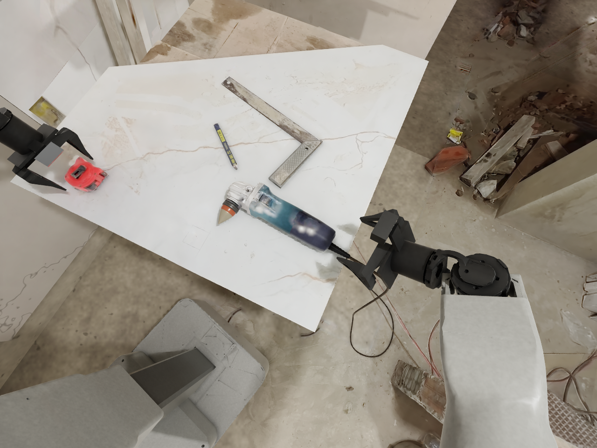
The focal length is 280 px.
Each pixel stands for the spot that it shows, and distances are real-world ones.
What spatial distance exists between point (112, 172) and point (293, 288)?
543 mm

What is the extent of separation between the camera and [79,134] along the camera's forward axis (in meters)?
0.73

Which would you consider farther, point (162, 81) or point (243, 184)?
point (162, 81)

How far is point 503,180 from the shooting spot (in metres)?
1.61

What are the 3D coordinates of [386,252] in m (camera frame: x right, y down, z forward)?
(0.142, 0.046, 0.447)

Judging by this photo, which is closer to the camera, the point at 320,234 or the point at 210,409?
the point at 320,234

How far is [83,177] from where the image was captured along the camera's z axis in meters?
0.66

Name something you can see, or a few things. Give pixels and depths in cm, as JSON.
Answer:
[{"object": "reddish-brown block", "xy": [445, 161], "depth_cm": 163.5}, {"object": "metal try square", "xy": [313, 144], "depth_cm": 72.5}, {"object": "black cord", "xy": [386, 289], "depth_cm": 67.9}, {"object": "grey beam", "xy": [498, 146], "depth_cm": 161.6}, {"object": "red tape measure", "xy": [80, 178], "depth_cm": 65.8}]

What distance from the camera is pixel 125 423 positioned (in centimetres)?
52.7

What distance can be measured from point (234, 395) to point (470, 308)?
1.08 meters

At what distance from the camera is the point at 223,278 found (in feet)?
2.06

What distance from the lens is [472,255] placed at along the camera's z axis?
382mm

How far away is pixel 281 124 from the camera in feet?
2.46

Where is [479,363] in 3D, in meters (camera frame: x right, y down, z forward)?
(0.183, 0.142, 0.281)

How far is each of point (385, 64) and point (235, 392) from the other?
129.4cm

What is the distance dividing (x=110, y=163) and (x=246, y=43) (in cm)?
53.3

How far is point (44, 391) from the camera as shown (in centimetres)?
45.8
